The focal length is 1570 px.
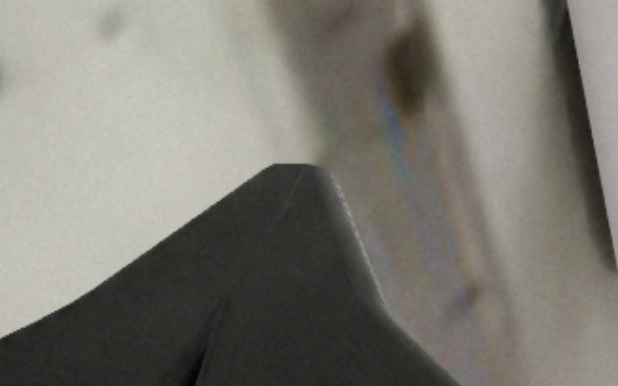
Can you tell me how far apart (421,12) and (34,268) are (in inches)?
2.34

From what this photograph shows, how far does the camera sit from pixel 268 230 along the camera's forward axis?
85 millimetres

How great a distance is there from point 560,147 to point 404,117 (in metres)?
0.037

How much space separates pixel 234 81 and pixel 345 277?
10.9 cm

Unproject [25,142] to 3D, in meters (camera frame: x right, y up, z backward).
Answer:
(-0.029, 0.005, -0.166)

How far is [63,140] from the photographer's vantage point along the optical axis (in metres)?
0.169

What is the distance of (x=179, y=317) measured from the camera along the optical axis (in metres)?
0.070

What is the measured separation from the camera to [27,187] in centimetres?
16.8

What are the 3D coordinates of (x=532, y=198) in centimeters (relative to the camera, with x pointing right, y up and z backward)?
(3.3, -0.1, -23.3)

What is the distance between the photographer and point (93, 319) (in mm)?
70

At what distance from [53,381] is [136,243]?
12.1 centimetres

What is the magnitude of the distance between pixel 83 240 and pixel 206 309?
0.354 ft

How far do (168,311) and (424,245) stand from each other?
0.494 ft

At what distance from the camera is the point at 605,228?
251 millimetres

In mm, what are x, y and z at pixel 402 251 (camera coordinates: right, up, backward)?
(13, -8, -217)

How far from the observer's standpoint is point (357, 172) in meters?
0.203

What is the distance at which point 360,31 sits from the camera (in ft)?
0.634

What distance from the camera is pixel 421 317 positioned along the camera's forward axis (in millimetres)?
226
